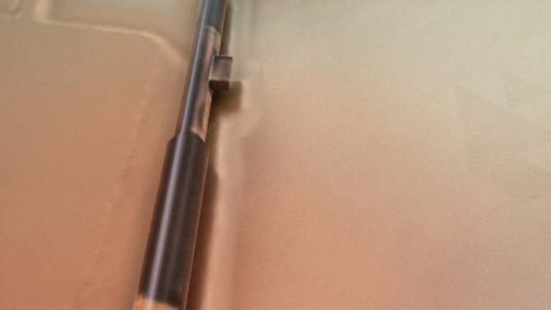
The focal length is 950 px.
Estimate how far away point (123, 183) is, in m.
0.250
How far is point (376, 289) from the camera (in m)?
0.204
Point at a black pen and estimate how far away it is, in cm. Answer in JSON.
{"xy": [157, 288], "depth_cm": 21.1}
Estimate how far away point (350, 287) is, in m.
0.207
